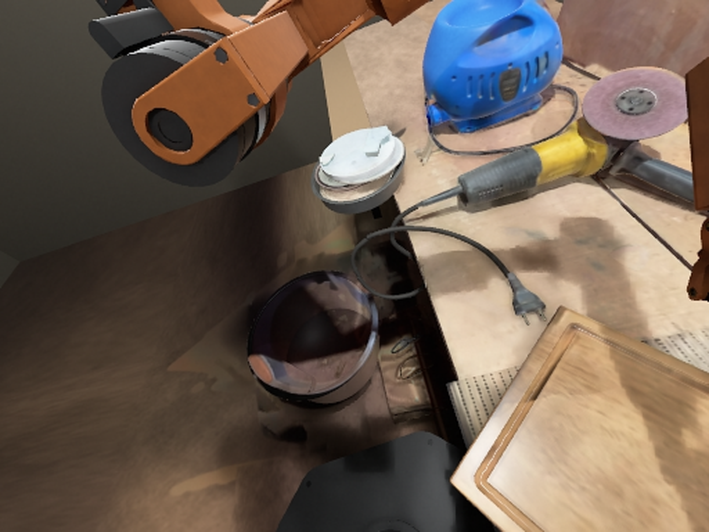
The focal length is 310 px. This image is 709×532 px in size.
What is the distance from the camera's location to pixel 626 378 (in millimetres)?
289

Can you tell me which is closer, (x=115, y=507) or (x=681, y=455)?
(x=681, y=455)

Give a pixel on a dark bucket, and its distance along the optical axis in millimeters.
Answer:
(337, 323), 1459 millimeters

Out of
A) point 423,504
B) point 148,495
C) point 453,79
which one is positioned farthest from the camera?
point 148,495

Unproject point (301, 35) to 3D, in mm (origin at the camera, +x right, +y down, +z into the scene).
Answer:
(-35, -153, 207)

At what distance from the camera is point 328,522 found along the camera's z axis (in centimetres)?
69.5

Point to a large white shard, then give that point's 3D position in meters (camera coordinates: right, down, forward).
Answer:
(381, 132), at (0.050, -0.249, 0.578)

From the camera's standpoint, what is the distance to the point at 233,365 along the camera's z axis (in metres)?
1.490

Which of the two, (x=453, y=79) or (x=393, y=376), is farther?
(x=393, y=376)

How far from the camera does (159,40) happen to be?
14.2cm

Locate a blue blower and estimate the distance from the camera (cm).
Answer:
[470, 65], 52.3 cm

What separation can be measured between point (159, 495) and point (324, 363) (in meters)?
0.806

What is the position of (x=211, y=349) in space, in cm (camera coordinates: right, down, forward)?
(-73.0, 42.6, 158.2)

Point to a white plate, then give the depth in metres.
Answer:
(395, 164), 0.547 metres

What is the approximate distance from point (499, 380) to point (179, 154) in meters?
0.353

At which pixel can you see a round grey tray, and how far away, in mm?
(349, 207), 549 mm

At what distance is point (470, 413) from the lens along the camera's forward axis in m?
0.326

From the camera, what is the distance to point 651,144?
471 millimetres

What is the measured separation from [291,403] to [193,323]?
807mm

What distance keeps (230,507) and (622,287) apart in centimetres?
137.7

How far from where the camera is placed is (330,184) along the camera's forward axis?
577mm

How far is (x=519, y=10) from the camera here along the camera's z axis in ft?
1.623

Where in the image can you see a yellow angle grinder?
(645,101)
